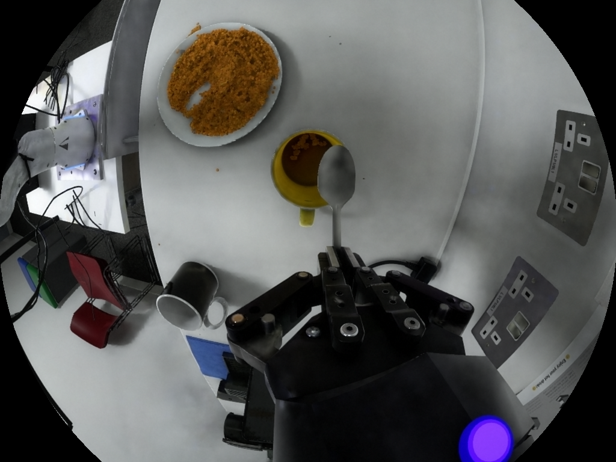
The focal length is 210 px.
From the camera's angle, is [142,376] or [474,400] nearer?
[474,400]

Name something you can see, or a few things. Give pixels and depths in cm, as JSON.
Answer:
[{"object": "plate", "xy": [183, 106], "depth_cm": 23.8}, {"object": "socket", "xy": [547, 213], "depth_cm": 14.0}, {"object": "silver spoon", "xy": [334, 177], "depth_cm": 17.1}]

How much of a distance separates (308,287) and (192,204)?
0.28 metres

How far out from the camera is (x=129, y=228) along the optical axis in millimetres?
503

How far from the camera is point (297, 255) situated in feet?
1.18

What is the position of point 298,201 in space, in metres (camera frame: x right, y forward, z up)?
(-0.011, 0.227, 0.032)

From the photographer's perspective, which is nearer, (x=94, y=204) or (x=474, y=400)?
(x=474, y=400)

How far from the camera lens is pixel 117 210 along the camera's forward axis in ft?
1.48

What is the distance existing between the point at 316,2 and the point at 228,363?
81.9cm

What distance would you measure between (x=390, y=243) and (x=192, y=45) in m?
0.45

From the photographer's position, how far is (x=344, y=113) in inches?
10.32

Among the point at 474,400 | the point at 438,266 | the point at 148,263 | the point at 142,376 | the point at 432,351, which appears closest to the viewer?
the point at 474,400

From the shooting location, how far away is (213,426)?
0.70m

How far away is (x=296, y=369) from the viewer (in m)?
0.06

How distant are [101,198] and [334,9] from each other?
74.6 centimetres

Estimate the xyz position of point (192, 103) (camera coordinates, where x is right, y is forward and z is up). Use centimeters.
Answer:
(-16.7, 23.8, 18.5)

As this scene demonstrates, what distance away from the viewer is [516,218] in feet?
0.64

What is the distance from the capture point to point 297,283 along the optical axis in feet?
0.37
